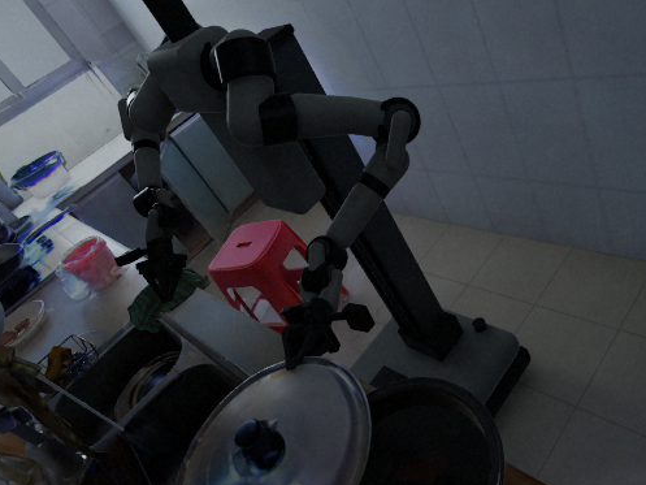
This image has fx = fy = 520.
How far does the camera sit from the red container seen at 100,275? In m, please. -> ~1.70 metres
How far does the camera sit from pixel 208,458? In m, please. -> ~0.73 metres
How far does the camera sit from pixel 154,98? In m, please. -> ~1.13 metres
